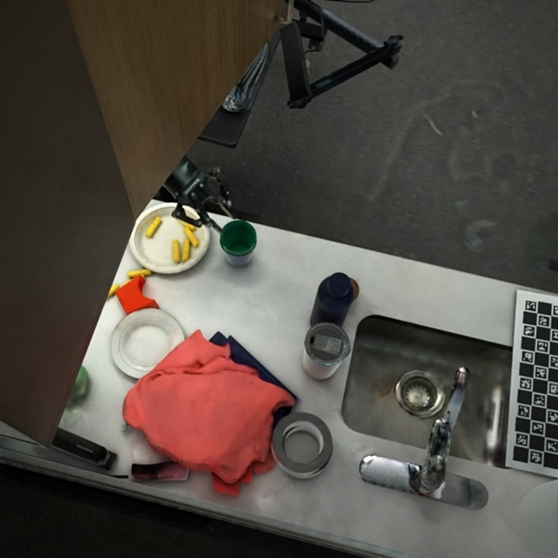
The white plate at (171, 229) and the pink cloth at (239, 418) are 0.48 m apart.
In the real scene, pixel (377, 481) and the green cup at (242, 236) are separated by 0.59 m, point to point.
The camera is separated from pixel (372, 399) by 1.51 m.
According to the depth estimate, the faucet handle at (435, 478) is 1.20 m from the camera.
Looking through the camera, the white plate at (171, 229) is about 1.49 m away.
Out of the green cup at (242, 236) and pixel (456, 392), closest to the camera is pixel (456, 392).
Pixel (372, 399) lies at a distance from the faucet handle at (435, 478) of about 0.33 m.
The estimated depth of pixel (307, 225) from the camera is 2.51 m.
